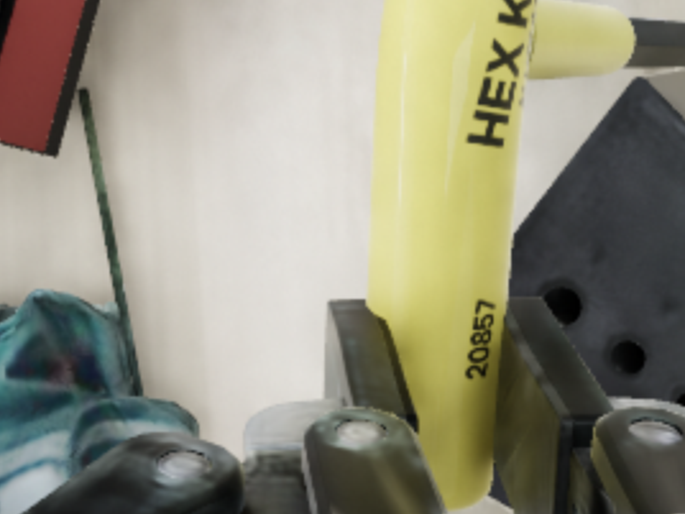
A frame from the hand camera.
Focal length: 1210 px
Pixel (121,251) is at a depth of 0.472 m.
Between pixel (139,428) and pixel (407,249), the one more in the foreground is pixel (407,249).
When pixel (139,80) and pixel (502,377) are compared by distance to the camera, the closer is pixel (502,377).
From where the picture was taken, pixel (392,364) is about 0.144 m away.
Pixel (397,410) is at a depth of 0.134 m.
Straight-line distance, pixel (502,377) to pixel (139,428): 0.286 m.
